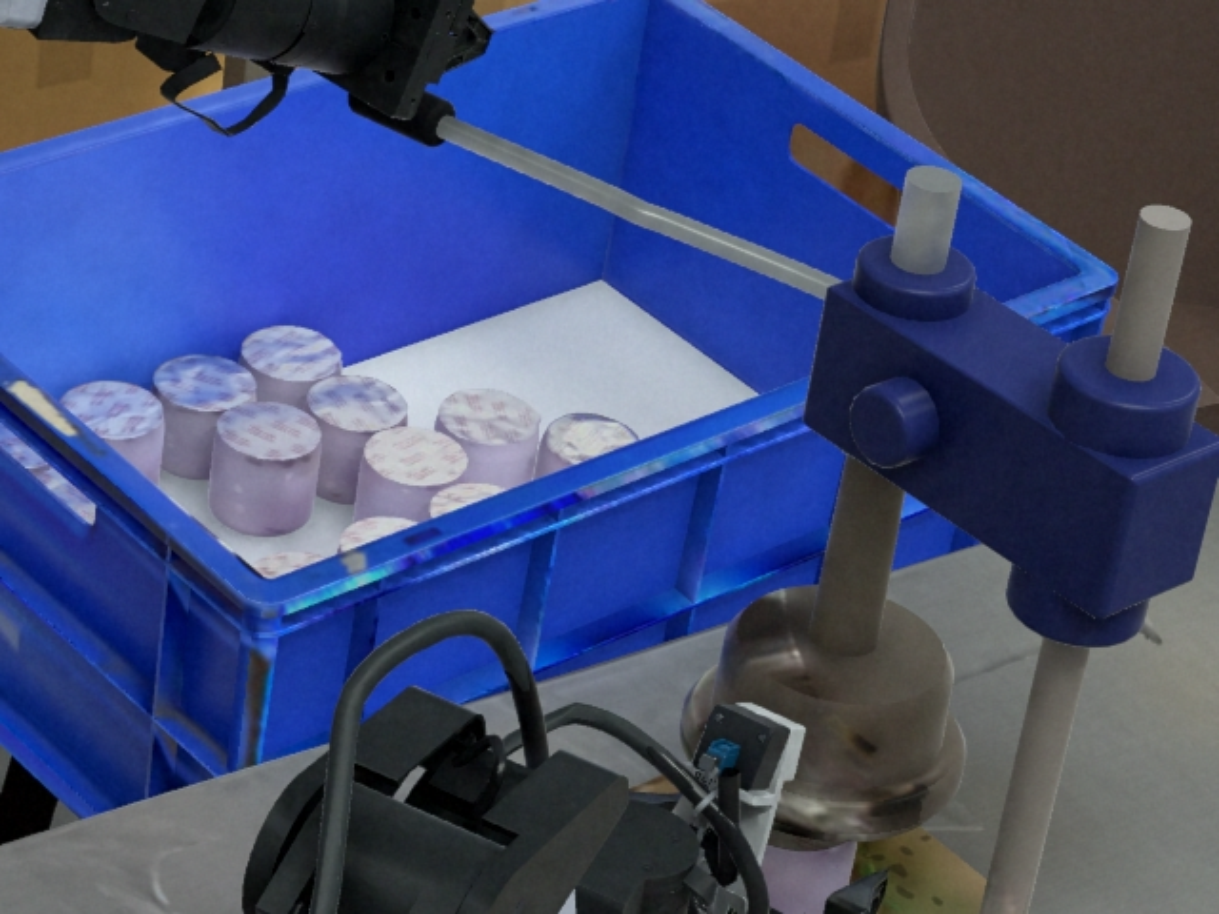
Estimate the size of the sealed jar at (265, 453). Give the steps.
Real size ≈ 8.3 cm
Edges: (256, 536), (272, 401)
Size in the image = √((272 − 256)² + (536 − 401)²) = 136 px
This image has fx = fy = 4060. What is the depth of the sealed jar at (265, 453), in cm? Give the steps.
Depth = focal length × real size / size in the image = 4060 × 8.3 / 136 = 247.8 cm
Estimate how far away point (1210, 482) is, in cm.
167.0
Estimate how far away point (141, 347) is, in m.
2.43
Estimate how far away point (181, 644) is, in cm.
207.5
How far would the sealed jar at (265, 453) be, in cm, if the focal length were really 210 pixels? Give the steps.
Depth = focal length × real size / size in the image = 210 × 8.3 / 136 = 12.8 cm
